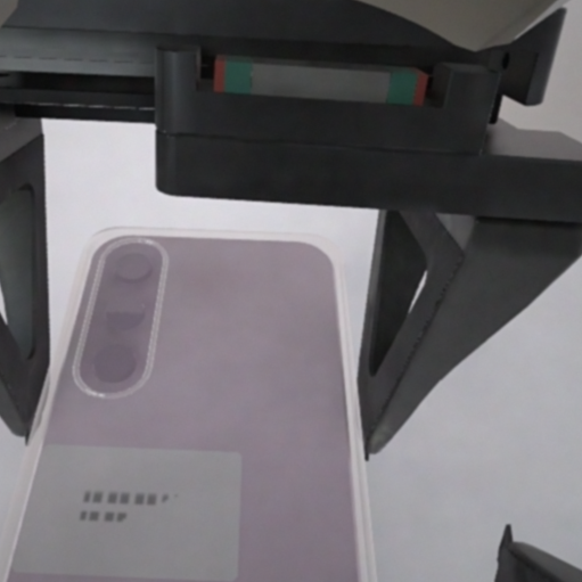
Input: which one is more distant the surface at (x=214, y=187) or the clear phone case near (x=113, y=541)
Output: The clear phone case near (x=113, y=541)
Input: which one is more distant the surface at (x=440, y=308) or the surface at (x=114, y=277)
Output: The surface at (x=114, y=277)
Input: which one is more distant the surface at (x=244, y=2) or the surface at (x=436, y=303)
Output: The surface at (x=436, y=303)
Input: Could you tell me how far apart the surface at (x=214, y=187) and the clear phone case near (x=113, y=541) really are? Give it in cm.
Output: 7.7 cm
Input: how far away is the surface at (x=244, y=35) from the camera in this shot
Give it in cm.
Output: 8.1 cm
